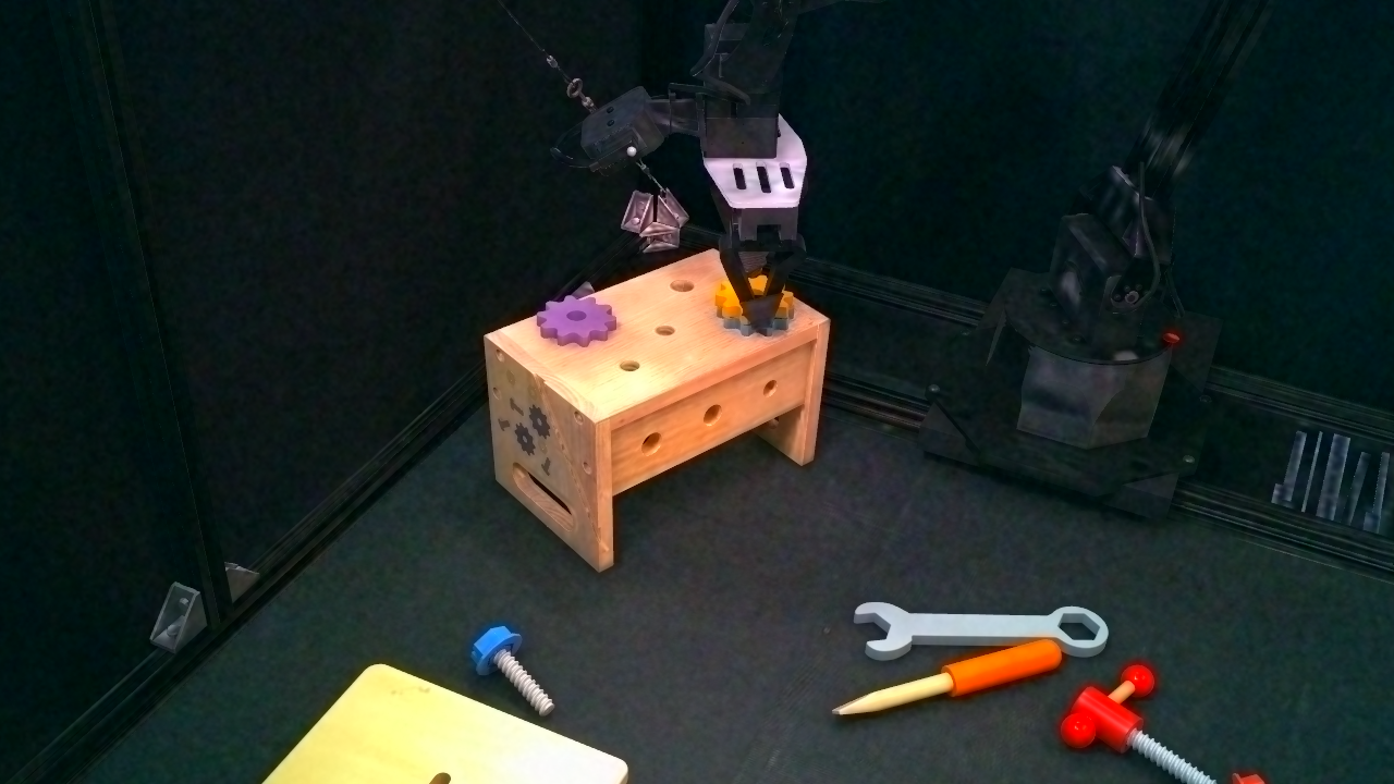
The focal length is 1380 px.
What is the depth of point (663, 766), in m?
0.798
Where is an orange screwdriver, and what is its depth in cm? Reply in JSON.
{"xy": [1035, 657], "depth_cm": 85.7}
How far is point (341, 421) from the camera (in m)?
0.953
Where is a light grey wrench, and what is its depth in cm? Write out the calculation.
Position in the image: (931, 629)
Opposite edges: (886, 631), (1108, 631)
Size in pixels = 1108 − 886 = 222 px
True size ≈ 14.4 cm
Depth = focal length × true size ÷ size in pixels = 1380 × 14.4 ÷ 222 = 89.5 cm
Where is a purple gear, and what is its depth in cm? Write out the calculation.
Position in the image: (577, 317)
Opposite edges: (537, 319), (616, 323)
Size in pixels = √((616 − 537)² + (323 − 319)²) = 79 px
True size ≈ 5.4 cm
Depth = focal length × true size ÷ size in pixels = 1380 × 5.4 ÷ 79 = 94.3 cm
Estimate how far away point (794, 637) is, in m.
0.888
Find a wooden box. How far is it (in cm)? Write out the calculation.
Position in the image: (686, 354)
Opposite edges: (495, 471), (827, 345)
Size in pixels = √((827 − 495)² + (471 − 345)²) = 355 px
True size ≈ 25.3 cm
Depth = focal length × true size ÷ size in pixels = 1380 × 25.3 ÷ 355 = 98.3 cm
